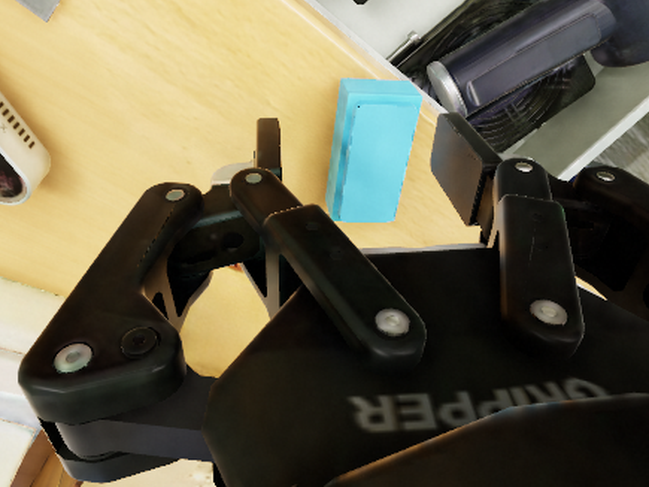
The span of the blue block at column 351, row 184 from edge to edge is 4 centimeters.
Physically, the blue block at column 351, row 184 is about 7 centimeters in length.
